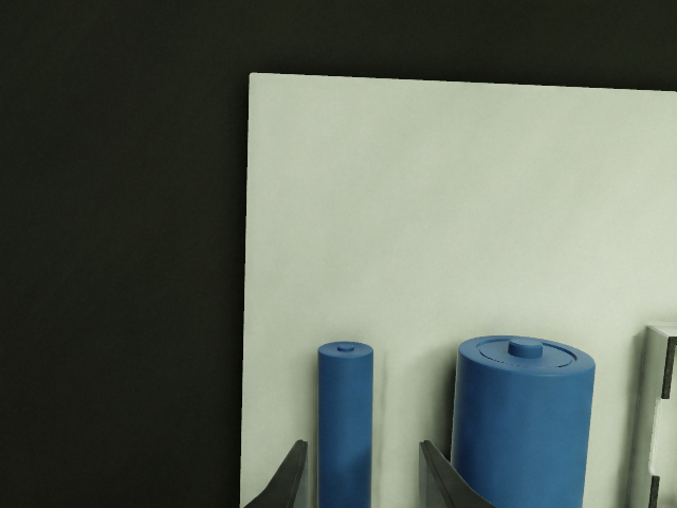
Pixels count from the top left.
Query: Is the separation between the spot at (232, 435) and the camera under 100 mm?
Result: No.
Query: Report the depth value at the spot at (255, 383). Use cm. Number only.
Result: 18.4
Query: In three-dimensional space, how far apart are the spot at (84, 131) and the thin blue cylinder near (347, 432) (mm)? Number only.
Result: 106
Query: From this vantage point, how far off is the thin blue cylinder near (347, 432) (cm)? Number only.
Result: 17.1
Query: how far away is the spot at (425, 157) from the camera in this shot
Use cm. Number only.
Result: 17.6
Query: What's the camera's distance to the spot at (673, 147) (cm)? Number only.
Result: 17.6
